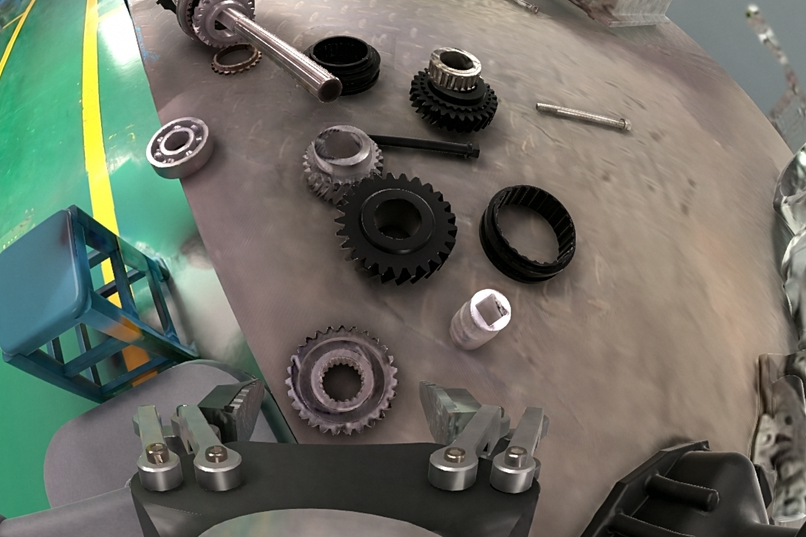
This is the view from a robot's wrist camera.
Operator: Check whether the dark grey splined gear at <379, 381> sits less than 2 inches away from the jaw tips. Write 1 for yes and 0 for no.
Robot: 1
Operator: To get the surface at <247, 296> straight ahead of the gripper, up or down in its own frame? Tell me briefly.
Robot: The gripper should go up.
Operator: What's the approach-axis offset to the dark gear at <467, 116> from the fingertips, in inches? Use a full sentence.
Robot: For the fingertips to be even with the dark gear at <467, 116>, the arm must advance 2.9 inches.
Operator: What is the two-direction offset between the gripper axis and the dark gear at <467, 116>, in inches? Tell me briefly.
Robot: You'd move 3.6 inches right and 6.7 inches up.
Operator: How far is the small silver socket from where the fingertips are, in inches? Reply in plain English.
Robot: Straight-line range from the fingertips to the small silver socket: 3.5 inches.
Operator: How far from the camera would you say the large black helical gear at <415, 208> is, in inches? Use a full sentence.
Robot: Along the camera's viewing axis, the large black helical gear at <415, 208> is 8.3 inches out.
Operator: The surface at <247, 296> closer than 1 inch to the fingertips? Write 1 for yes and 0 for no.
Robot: 0
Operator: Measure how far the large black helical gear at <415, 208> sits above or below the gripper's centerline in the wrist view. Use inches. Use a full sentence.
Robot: The end-effector-frame vertical offset from the gripper line to the large black helical gear at <415, 208> comes out to 3.6 inches up.
